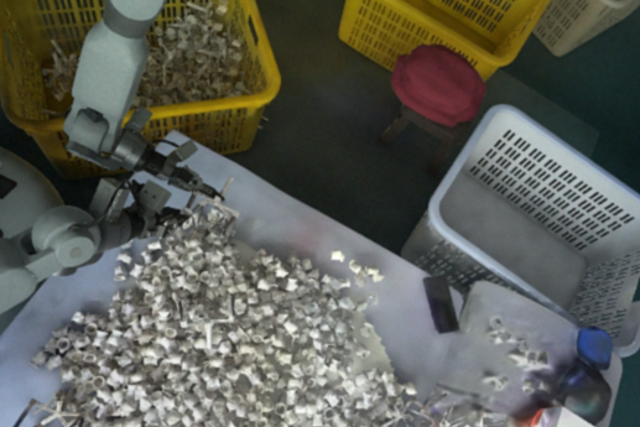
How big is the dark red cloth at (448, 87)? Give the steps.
Actual size ≈ 33.6 cm
Edge pixels: (396, 61), (480, 103)
Apparent size = √((480 − 396)² + (103 − 61)²) = 94 px
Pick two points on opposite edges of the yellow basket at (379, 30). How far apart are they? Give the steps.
Actual size ≈ 75.7 cm
Edge pixels: (340, 21), (536, 21)
Apparent size = 536 − 340 = 196 px
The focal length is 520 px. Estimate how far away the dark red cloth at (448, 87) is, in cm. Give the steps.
Distance = focal length × actual size ÷ apparent size = 520 × 33.6 ÷ 94 = 185.9 cm
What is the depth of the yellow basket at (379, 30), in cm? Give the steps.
Distance = focal length × actual size ÷ apparent size = 520 × 75.7 ÷ 196 = 200.8 cm
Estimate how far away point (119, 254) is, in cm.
121.7
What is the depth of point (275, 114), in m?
2.005
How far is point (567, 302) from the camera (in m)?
1.988
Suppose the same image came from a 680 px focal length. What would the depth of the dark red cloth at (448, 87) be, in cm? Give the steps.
Distance = focal length × actual size ÷ apparent size = 680 × 33.6 ÷ 94 = 243.1 cm
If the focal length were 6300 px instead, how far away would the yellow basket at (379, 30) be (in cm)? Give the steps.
Distance = focal length × actual size ÷ apparent size = 6300 × 75.7 ÷ 196 = 2433.2 cm
